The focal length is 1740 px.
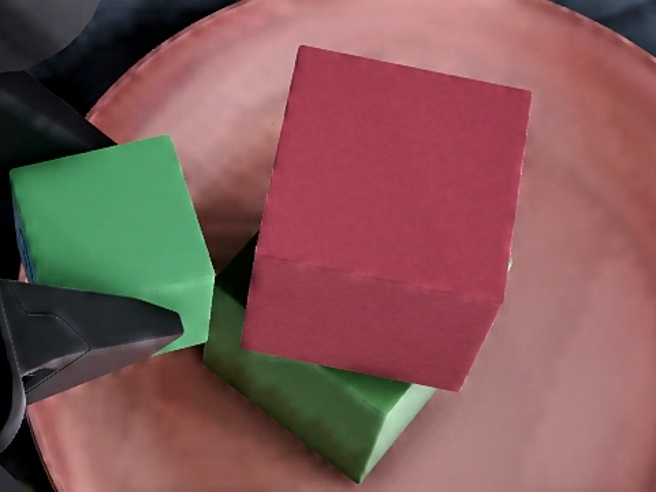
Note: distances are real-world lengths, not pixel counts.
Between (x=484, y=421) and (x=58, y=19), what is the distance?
0.848ft

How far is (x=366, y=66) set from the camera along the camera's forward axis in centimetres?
36.1

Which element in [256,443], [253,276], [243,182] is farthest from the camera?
[243,182]

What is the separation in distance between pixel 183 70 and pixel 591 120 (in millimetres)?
111

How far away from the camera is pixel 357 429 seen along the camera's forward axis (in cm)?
39.8

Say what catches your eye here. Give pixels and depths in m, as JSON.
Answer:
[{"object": "red cube", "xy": [364, 223], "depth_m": 0.345}, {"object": "small green block", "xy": [112, 231], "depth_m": 0.293}]

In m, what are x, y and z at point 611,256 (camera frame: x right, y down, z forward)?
(0.075, 0.003, 0.461)

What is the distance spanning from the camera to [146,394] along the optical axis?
1.409ft

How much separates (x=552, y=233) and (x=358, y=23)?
7.7 cm

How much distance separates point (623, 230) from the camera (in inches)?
18.27

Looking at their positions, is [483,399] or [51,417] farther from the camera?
[483,399]

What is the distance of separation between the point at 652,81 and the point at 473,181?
12.9 centimetres

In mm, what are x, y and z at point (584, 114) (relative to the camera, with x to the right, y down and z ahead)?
(69, -36, 472)

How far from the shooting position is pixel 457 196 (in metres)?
0.35

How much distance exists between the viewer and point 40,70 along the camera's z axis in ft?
1.56

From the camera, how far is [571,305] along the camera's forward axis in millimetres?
453

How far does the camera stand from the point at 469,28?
0.47 meters

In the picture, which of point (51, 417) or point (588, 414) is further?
point (588, 414)
